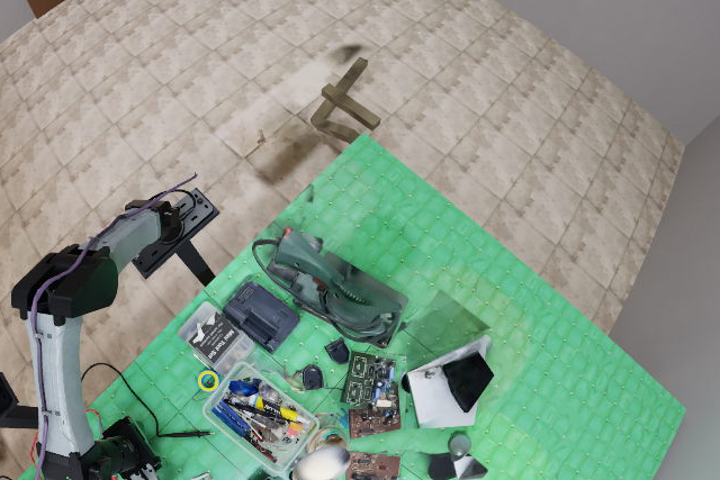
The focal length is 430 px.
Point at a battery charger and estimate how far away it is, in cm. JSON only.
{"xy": [273, 327], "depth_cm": 74.5}
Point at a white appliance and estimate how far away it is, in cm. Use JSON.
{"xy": [458, 381], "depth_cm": 69.1}
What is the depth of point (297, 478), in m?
0.469
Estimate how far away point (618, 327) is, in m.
1.513
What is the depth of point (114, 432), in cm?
55.3
